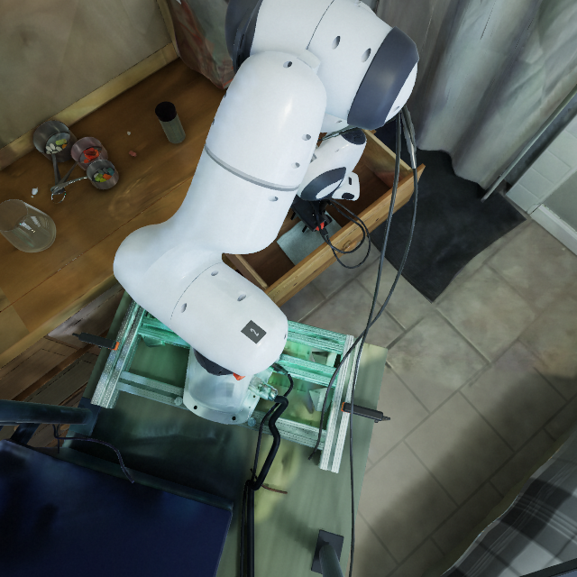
Quick one: depth of the cylindrical container at [176, 129]? 93.0 centimeters
Based on this photo, what's the distance between the steel measuring cups at [72, 148] and the cylindrical container at [176, 129]? 23.7 centimeters
What is the distance between the camera and the steel measuring cups at [72, 148]? 93.9 centimeters
What's the distance to the spot at pixel [345, 489] from the camera position? 82.6 centimeters
Which is more close to camera, the spot at pixel [398, 8] or the spot at pixel [120, 347]? The spot at pixel [120, 347]
Which object lies further away from the lens, the spot at pixel [269, 171] or the spot at pixel [163, 198]? The spot at pixel [163, 198]
Could you figure out which of the clear stemless glass at [30, 237] and the spot at pixel [420, 447] is farther away? The spot at pixel [420, 447]
